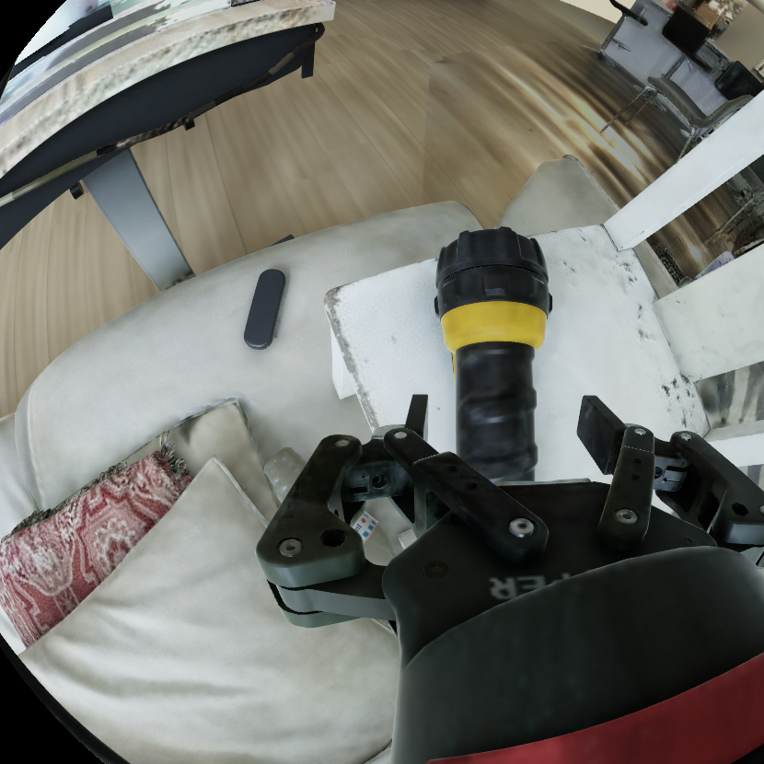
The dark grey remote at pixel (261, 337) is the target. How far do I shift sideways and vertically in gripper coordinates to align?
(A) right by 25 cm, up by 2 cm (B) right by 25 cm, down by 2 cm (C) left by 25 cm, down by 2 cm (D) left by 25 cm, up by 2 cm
(C) left by 25 cm, down by 2 cm
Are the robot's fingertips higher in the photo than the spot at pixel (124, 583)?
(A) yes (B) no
(A) yes
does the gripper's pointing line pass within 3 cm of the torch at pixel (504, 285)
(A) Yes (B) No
(B) No
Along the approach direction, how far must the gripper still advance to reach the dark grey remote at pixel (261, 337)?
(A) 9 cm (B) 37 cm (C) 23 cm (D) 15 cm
(C) 23 cm
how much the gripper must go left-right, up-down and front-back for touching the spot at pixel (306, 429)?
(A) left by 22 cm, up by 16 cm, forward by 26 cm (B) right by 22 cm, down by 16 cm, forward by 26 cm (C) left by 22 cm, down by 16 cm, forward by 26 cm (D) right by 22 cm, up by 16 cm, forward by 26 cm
(C) left by 22 cm, down by 16 cm, forward by 26 cm
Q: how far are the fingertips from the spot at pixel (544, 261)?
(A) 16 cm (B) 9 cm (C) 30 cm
(B) 9 cm
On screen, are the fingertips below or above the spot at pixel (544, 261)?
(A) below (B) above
(A) below
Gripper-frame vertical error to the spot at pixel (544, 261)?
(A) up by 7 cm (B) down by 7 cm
(A) up by 7 cm
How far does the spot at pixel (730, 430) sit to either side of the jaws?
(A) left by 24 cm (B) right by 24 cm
(B) right by 24 cm
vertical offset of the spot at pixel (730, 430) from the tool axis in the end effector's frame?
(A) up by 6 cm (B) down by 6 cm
(B) down by 6 cm
